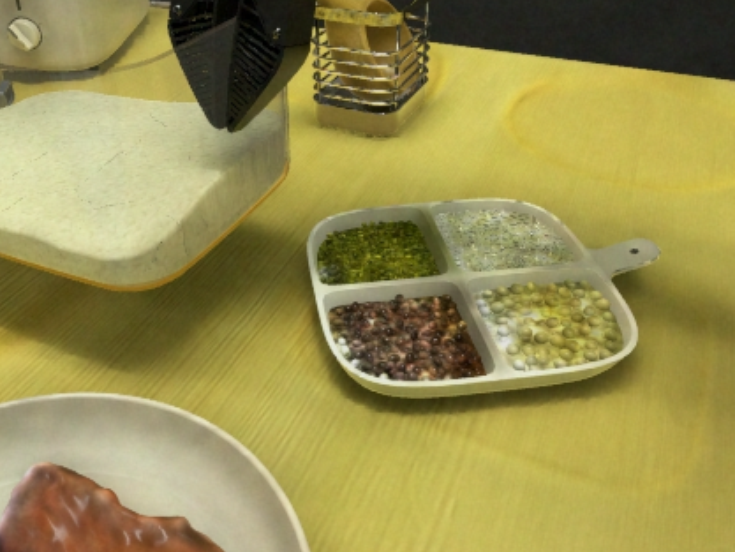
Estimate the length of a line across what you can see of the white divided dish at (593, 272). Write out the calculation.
Real size ≈ 16.4 cm
Edge pixels: (317, 309), (612, 284)
Size in the image = √((612 - 317)² + (309 - 284)²) = 296 px
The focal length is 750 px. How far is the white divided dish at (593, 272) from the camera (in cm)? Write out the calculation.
Distance = focal length × real size / size in the image = 750 × 16.4 / 296 = 41.6 cm
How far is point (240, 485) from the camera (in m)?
0.306
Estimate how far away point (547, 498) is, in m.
0.319
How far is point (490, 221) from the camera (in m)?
0.480
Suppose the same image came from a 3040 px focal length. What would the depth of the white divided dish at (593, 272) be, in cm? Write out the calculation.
Distance = focal length × real size / size in the image = 3040 × 16.4 / 296 = 168.4 cm
